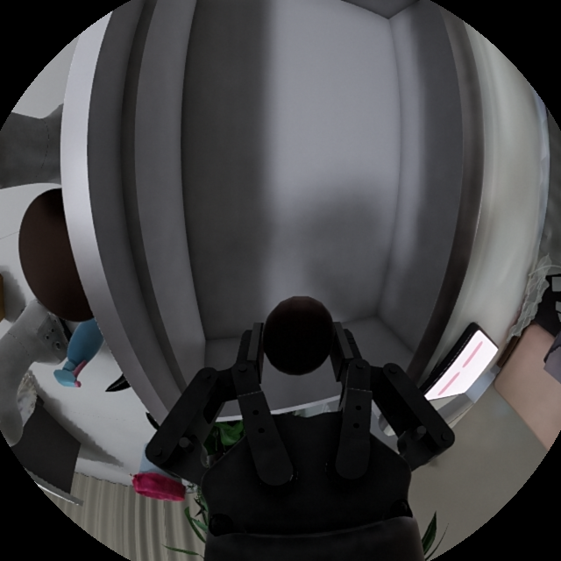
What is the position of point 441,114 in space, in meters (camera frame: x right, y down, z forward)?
(0.185, -0.191, 0.151)

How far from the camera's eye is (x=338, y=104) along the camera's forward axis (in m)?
0.197

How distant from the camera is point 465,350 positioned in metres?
0.116

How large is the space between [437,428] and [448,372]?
8.2 cm

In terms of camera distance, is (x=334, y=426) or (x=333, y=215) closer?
(x=334, y=426)

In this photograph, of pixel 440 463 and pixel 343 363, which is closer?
pixel 343 363

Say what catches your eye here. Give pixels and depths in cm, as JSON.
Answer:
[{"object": "big-leaved green plant", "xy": [202, 509], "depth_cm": 31.6}, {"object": "dark brown ball", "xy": [289, 337], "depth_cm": 11.8}, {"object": "phone", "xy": [451, 380], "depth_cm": 13.8}]

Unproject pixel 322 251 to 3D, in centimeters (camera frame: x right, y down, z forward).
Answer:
(5.3, -3.8, 27.6)

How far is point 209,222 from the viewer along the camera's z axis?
229 mm

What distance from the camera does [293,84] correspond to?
0.178 metres

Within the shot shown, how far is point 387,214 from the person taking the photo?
27.5 centimetres

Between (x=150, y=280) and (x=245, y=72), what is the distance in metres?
0.236

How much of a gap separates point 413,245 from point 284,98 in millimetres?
242

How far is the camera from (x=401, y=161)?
0.240 metres

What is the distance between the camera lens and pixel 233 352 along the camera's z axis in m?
0.275

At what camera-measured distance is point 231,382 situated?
0.338 feet

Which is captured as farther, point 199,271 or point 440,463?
point 440,463

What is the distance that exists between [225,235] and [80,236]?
17.8cm
